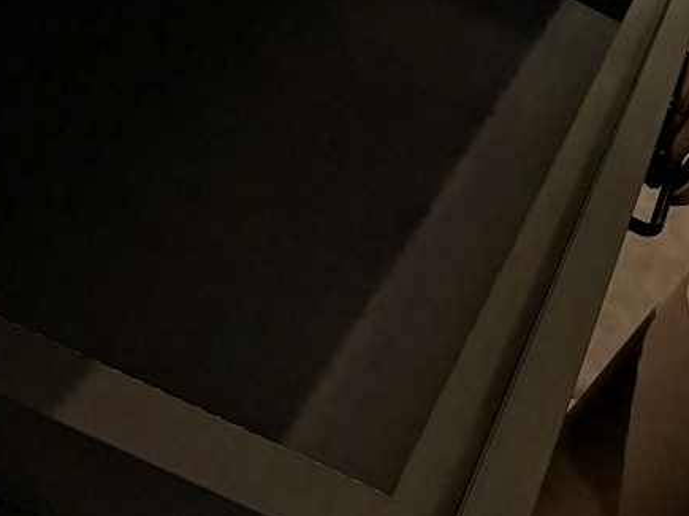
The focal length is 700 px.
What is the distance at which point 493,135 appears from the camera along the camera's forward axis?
1.513 ft

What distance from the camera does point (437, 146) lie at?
1.465 ft

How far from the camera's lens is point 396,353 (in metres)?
0.35

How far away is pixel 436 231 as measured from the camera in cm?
40.1

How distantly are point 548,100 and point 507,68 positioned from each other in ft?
0.13

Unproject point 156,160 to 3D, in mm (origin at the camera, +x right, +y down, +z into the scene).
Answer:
(-93, -49, 409)

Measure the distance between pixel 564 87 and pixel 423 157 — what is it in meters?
0.14

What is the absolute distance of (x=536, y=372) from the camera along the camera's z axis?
21.5 centimetres

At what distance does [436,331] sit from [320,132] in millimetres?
150

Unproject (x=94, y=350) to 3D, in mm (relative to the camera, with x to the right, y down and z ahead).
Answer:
(-102, 41, 334)

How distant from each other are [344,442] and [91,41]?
0.937 feet

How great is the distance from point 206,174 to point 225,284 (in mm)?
73

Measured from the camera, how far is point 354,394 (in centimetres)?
33.1

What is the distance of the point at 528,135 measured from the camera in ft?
1.53

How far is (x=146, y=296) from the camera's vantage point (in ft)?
1.16

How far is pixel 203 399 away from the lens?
12.73 inches

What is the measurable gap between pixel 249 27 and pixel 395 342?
0.25 meters

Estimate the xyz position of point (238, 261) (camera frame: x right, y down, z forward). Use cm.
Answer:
(-4.8, 0.3, 37.3)
